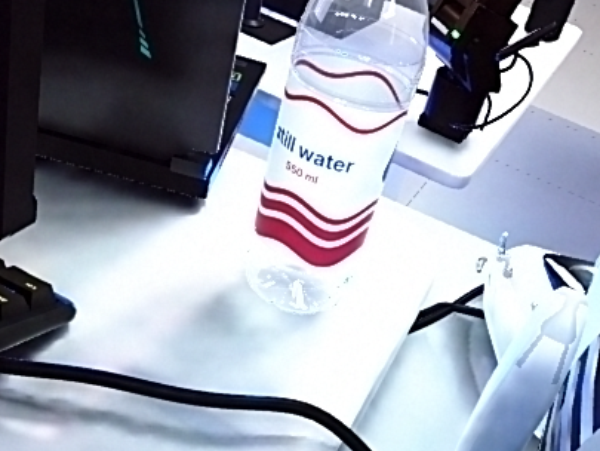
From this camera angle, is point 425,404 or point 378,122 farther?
point 425,404

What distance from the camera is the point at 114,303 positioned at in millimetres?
419

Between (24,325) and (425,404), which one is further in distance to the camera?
(425,404)

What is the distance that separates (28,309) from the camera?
14.53 inches

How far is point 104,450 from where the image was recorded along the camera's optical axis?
34.0 cm

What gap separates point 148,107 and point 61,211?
0.264 ft

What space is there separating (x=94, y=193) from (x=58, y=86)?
2.64 inches

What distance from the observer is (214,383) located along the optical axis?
0.386 metres

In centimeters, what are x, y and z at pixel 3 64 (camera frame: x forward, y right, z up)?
(19.7, -7.1, 3.9)

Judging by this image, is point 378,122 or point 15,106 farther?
point 378,122

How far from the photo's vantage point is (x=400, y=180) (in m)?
1.520

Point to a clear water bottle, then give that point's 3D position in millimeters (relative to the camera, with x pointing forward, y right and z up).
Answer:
(322,163), at (386, 11, 30)

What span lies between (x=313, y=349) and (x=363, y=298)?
6.2 cm

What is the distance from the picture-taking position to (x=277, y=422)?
374mm

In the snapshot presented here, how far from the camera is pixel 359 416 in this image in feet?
1.284

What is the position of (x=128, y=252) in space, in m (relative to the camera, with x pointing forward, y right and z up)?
(0.458, -0.098, -0.016)

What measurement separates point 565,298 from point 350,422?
21.3 cm

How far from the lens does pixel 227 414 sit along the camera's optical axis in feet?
1.217
